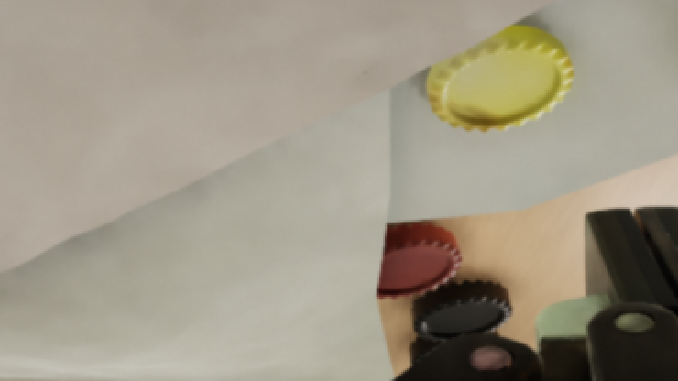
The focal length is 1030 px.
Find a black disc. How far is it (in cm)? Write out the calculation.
Pixel: (490, 304)
Endpoints: (412, 318), (511, 300)
Size in the image = sqrt((511 - 412)**2 + (318 - 300)**2) = 101 px
Physical size ~ 3.1 cm
Distance = focal length * physical size / size in the image = 1030 * 3.1 / 101 = 31.6 cm
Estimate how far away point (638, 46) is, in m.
0.222
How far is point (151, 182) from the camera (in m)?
0.191
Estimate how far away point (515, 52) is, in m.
0.214
